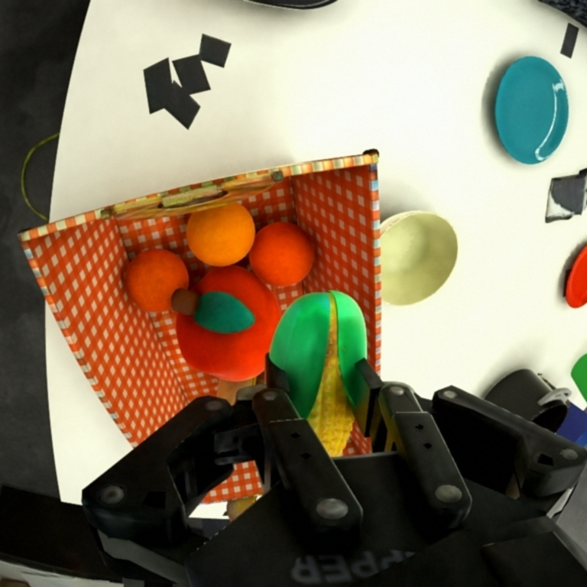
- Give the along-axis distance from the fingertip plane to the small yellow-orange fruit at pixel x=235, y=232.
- roughly 8.7 cm
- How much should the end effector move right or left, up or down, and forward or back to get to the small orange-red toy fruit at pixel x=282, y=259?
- left 0.5 cm, then up 3.7 cm, then forward 9.5 cm
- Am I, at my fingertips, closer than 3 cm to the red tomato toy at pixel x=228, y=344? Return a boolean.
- false
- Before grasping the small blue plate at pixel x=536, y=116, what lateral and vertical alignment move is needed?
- right 22.7 cm, then up 16.6 cm
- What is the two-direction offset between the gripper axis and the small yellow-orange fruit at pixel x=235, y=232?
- left 3.6 cm, then up 5.5 cm
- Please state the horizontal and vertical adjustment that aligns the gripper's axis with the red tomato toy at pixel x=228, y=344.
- left 4.1 cm, then down 1.3 cm
